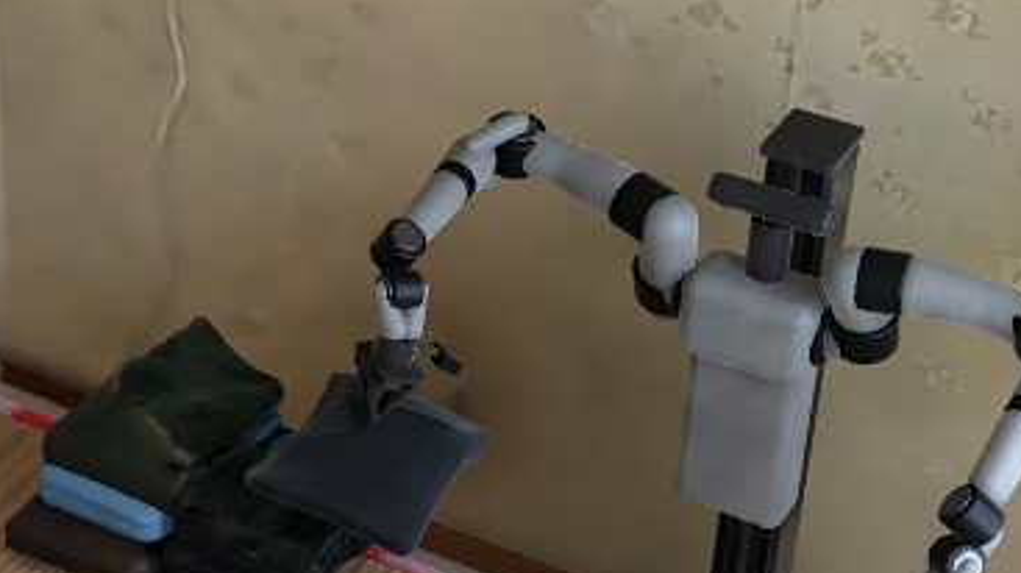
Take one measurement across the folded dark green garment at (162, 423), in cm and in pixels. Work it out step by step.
Physical size ≈ 20.6 cm
Opposite edges: (111, 374), (208, 466)
Apparent size = √((208 - 111)² + (466 - 374)²) = 134 px
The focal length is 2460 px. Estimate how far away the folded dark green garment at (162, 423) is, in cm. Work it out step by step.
Distance = focal length · physical size / apparent size = 2460 · 20.6 / 134 = 378.2 cm
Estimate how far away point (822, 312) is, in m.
3.399
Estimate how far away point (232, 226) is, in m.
4.477
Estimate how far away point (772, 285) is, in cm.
342.4
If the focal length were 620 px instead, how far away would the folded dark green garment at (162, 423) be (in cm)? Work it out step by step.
Distance = focal length · physical size / apparent size = 620 · 20.6 / 134 = 95.3 cm
